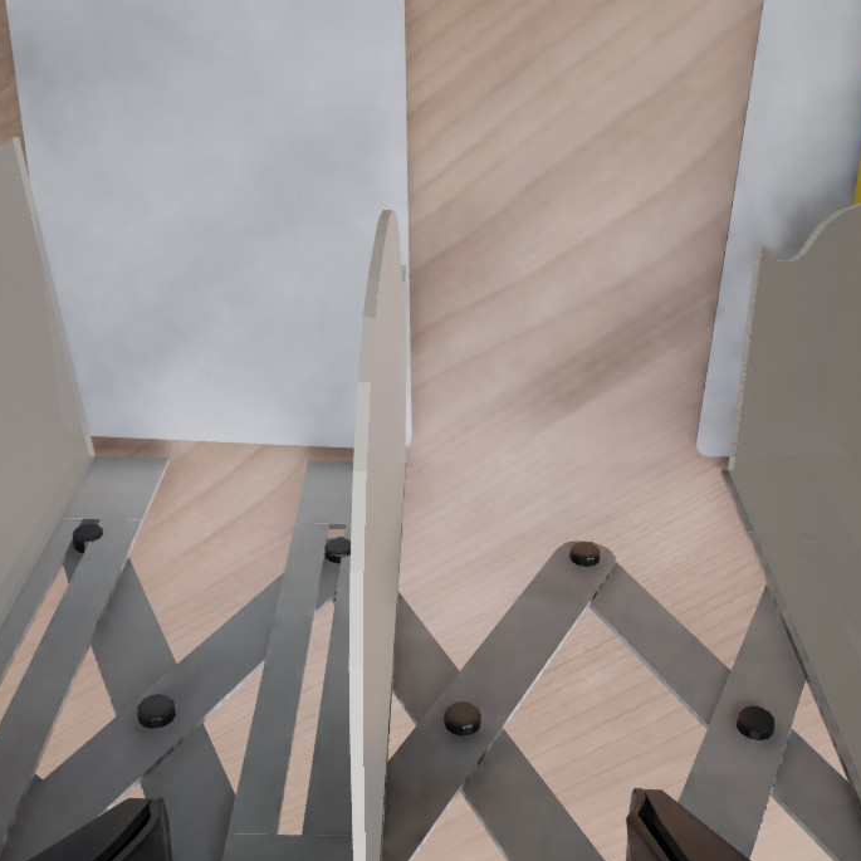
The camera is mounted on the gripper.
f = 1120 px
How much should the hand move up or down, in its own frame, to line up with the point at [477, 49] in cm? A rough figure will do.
Up by 9 cm
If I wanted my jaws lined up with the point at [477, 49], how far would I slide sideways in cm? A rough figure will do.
Right by 1 cm
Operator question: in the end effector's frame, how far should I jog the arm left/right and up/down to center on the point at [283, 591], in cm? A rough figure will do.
Left by 3 cm, then down by 2 cm
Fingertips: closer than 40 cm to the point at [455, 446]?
Yes
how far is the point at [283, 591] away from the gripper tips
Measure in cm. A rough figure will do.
11 cm
